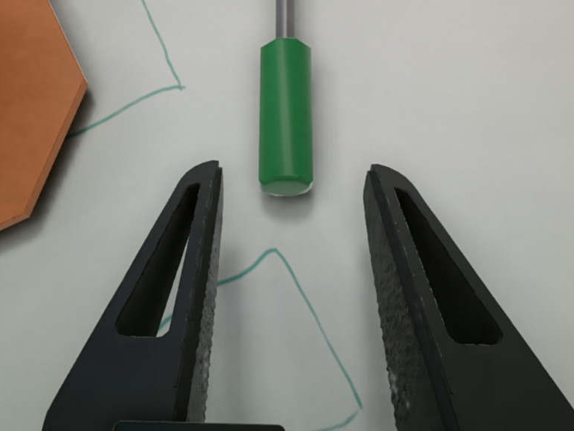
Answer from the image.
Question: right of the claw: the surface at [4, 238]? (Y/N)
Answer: N.

